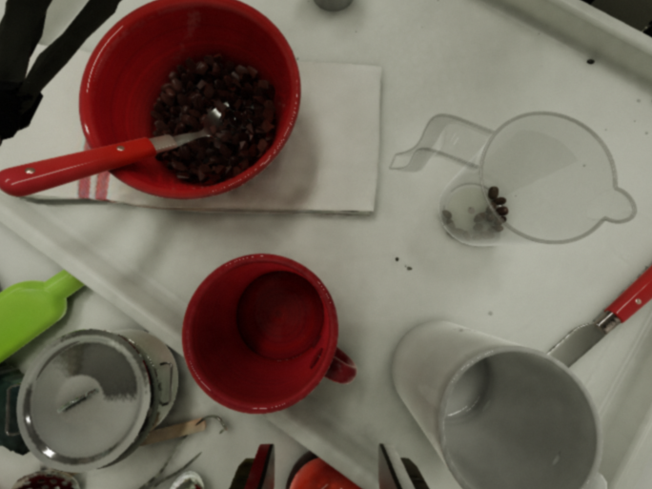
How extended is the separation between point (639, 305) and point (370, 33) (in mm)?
338

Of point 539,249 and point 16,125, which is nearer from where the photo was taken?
point 16,125

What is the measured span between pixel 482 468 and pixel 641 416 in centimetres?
15.2

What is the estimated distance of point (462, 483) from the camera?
13.6cm

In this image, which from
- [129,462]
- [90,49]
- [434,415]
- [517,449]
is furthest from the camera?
[90,49]

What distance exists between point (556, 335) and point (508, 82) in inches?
9.29

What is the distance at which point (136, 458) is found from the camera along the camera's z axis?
8.91 inches

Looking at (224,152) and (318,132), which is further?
(318,132)

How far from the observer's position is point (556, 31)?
274 mm

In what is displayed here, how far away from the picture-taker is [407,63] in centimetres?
27.2

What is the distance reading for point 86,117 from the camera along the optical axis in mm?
196

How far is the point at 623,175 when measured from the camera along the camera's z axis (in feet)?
0.854

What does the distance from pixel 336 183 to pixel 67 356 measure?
9.89 inches

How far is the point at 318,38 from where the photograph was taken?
10.82 inches

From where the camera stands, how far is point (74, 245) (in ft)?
0.758

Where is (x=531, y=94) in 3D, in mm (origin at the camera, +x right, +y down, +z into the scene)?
(195, -143, 270)

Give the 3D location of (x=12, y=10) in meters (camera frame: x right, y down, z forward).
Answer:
(-0.092, -0.068, 0.078)

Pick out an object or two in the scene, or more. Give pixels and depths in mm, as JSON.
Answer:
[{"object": "red handled knife", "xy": [645, 283], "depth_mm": 237}, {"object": "dark brown chunks", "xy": [269, 118], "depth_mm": 232}, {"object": "clear jug", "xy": [560, 188], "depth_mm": 203}]
